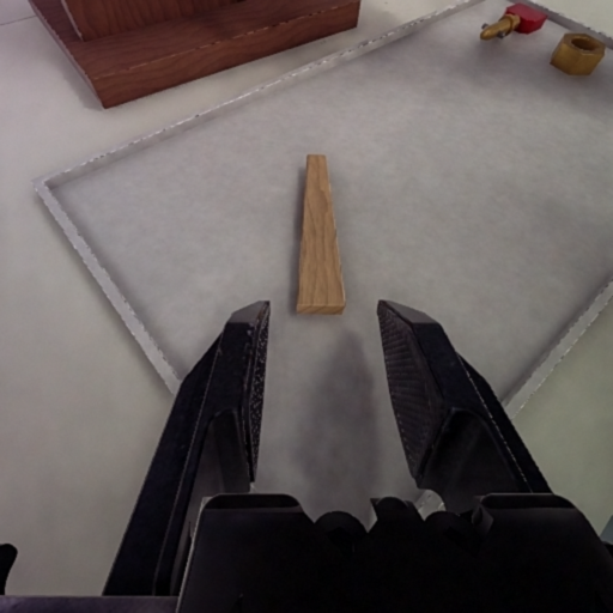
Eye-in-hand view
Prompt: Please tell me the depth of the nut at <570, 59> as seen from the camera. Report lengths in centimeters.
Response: 20.9 cm

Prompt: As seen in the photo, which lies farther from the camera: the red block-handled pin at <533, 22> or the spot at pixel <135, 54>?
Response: the red block-handled pin at <533, 22>

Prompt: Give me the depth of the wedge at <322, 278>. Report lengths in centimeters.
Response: 12.4 cm

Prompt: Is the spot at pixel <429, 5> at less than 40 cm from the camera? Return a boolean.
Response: true

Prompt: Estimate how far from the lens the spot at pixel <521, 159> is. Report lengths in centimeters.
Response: 17.3 cm

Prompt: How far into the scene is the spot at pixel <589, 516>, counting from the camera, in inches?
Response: 4.1 in

